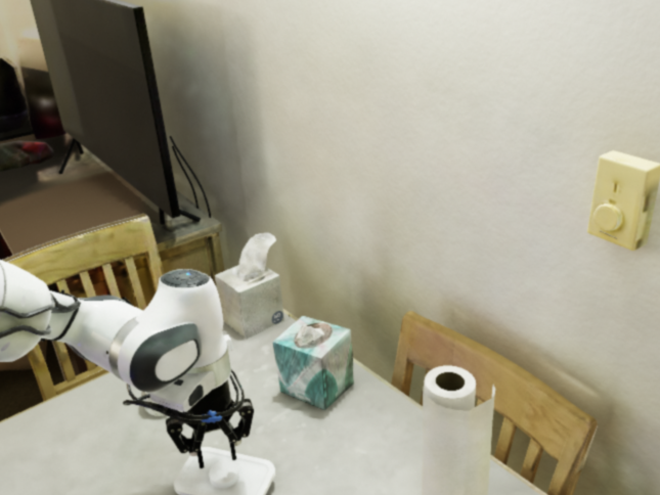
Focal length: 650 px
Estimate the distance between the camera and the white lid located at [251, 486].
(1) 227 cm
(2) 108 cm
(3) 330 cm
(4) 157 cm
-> 2
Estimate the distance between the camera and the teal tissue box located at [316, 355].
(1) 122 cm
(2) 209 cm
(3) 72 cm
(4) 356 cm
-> 1
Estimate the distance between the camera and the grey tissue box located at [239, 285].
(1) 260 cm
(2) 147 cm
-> 2
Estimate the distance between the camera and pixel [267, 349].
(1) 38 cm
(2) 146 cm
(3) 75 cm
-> 2
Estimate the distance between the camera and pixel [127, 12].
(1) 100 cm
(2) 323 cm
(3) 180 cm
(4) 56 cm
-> 3
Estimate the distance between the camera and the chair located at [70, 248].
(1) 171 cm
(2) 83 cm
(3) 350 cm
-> 1
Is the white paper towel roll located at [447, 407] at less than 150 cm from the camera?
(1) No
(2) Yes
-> 2
